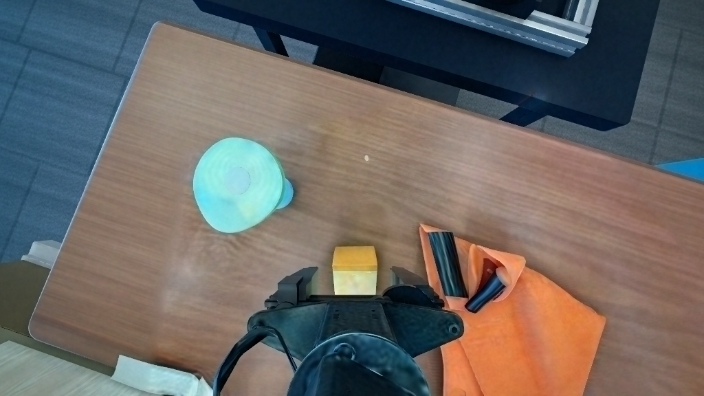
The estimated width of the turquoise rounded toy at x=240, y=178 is 0.06 meters.
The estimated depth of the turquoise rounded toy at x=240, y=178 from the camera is 0.14 meters.
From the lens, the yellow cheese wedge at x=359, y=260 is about 0.18 meters away.
